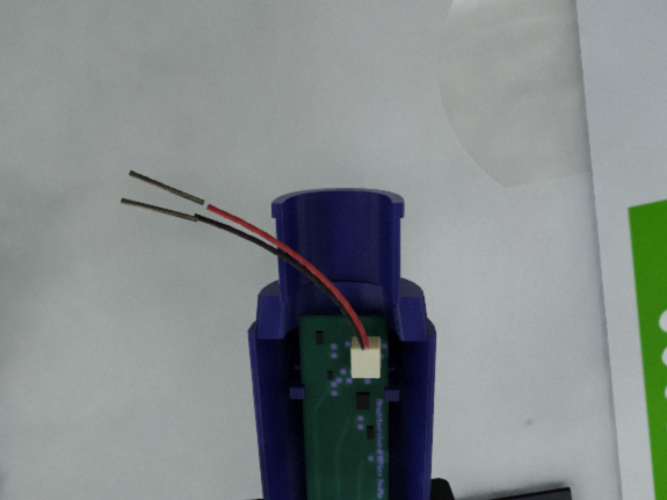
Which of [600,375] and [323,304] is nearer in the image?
[323,304]

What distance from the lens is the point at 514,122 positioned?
21.3 centimetres

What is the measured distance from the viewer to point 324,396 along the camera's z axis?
0.514ft

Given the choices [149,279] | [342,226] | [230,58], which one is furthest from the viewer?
[149,279]

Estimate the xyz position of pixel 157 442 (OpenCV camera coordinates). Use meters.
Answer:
(-0.061, 0.067, 0.246)

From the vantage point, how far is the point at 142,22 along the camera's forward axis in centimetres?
20.2

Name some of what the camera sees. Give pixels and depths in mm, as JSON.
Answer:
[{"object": "blue shell", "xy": [323, 433], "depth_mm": 160}]

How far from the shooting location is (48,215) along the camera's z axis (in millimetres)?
219

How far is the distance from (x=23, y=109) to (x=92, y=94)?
0.070 feet

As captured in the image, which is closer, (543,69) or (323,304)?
(323,304)

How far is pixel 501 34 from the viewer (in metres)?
0.205

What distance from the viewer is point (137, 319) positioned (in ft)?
0.758

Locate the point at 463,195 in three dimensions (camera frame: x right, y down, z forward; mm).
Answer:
(40, -17, 220)

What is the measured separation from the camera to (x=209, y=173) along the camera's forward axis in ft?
0.709

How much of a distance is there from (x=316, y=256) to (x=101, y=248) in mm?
101

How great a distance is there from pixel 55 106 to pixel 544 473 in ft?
0.672

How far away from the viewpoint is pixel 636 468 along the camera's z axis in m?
0.250

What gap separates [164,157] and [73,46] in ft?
0.132
